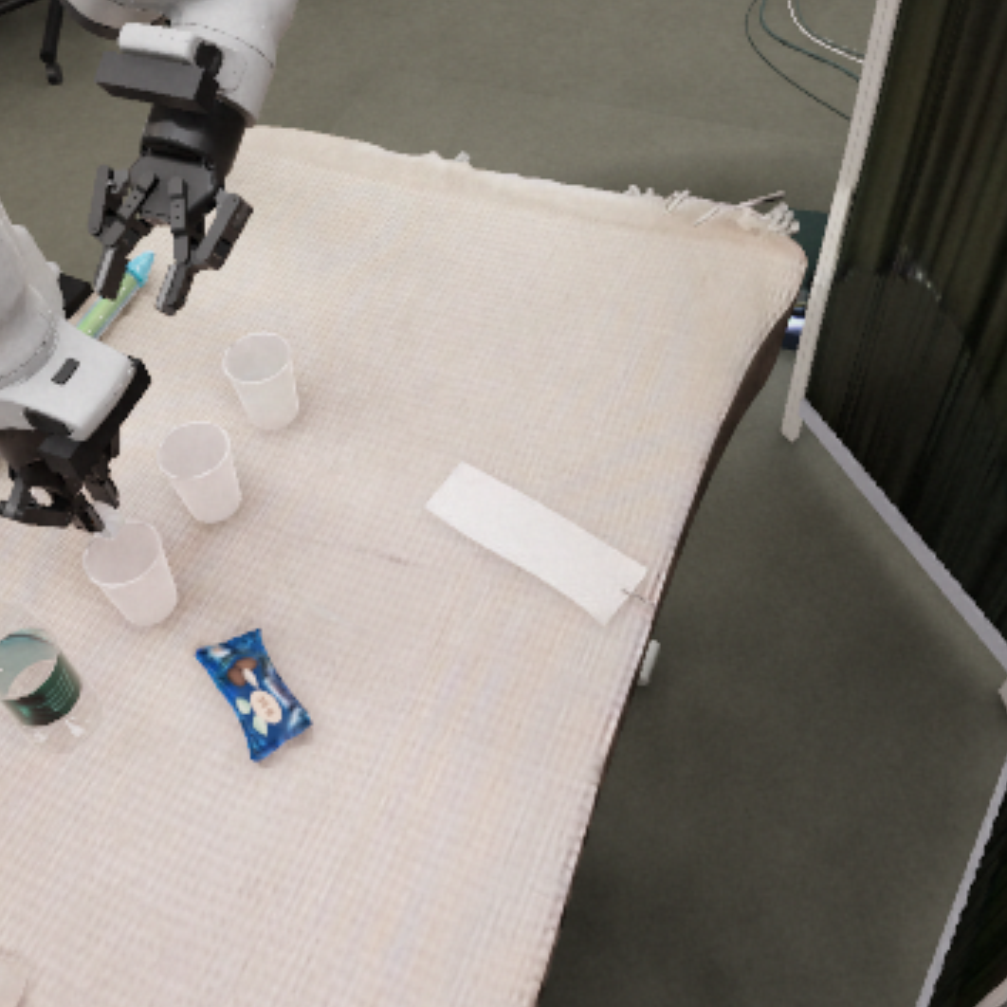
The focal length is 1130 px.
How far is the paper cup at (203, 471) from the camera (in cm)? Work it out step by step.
Actual size ≈ 9.5 cm
Opposite edges: (181, 427), (226, 517)
Size in pixels = √((226 - 181)² + (517 - 427)²) = 101 px
Depth = focal length × actual size / size in pixels = 1130 × 9.5 / 101 = 106.3 cm
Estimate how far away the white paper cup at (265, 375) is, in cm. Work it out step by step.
Actual size ≈ 9.7 cm
Opposite edges: (243, 335), (291, 420)
Size in pixels = √((291 - 243)² + (420 - 335)²) = 98 px
Depth = focal length × actual size / size in pixels = 1130 × 9.7 / 98 = 111.8 cm
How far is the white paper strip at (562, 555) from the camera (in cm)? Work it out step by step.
Actual size ≈ 20.3 cm
Opposite edges: (446, 480), (626, 597)
Size in pixels = √((626 - 446)² + (597 - 480)²) = 215 px
Depth = focal length × actual size / size in pixels = 1130 × 20.3 / 215 = 106.7 cm
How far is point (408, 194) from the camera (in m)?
1.354
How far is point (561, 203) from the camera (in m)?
1.313
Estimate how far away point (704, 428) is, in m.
1.081
